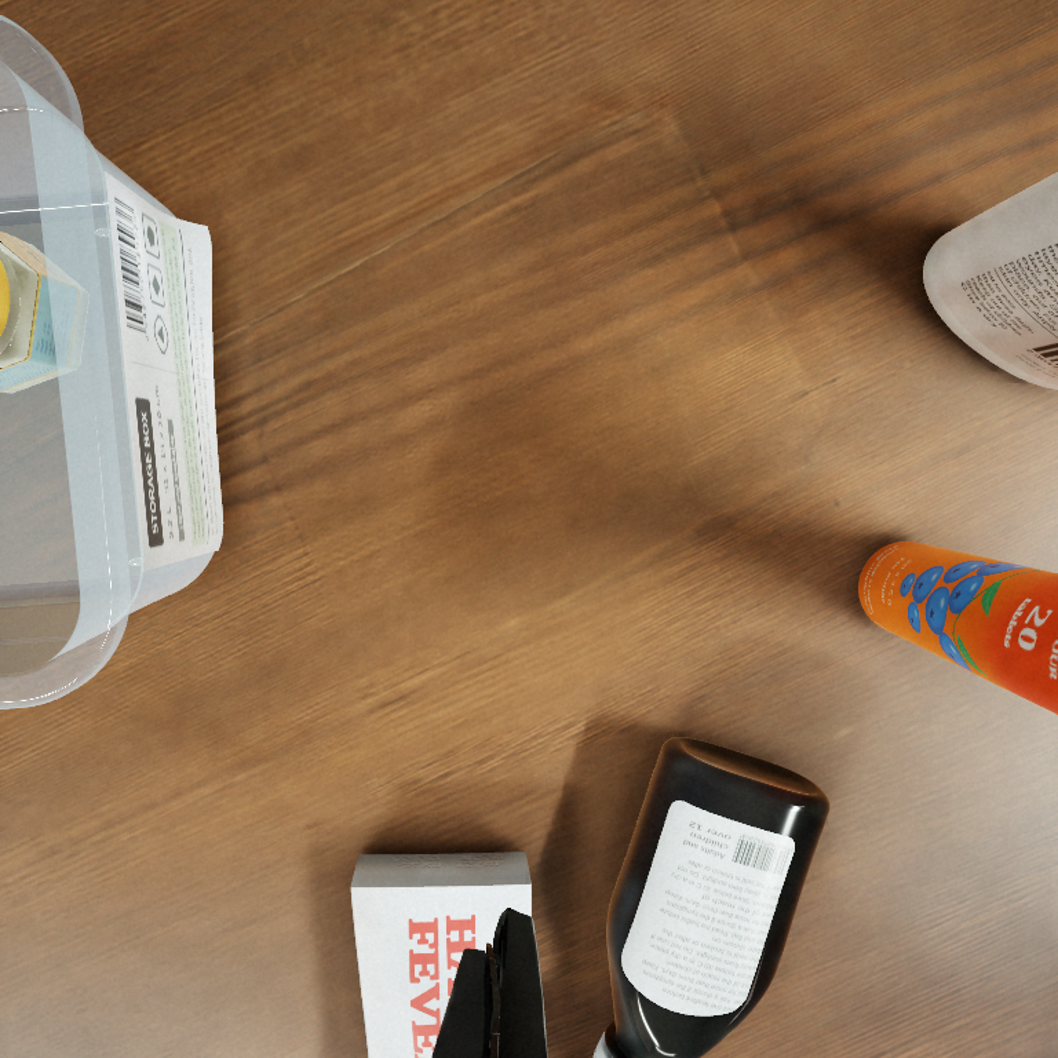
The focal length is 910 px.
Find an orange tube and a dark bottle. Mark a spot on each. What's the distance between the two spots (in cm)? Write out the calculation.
Orange tube: at (991, 620), depth: about 19.3 cm
Dark bottle: at (708, 944), depth: about 24.7 cm
Gap across the image: about 10.5 cm
Depth gap = 24.7 - 19.3 = 5.4 cm
Distance = sqrt(gap across the image^2 + depth gap^2) = sqrt(10.5^2 + 5.4^2) = 11.8 cm
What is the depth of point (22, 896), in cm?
28.4
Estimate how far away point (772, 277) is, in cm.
26.6
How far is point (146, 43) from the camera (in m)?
0.264
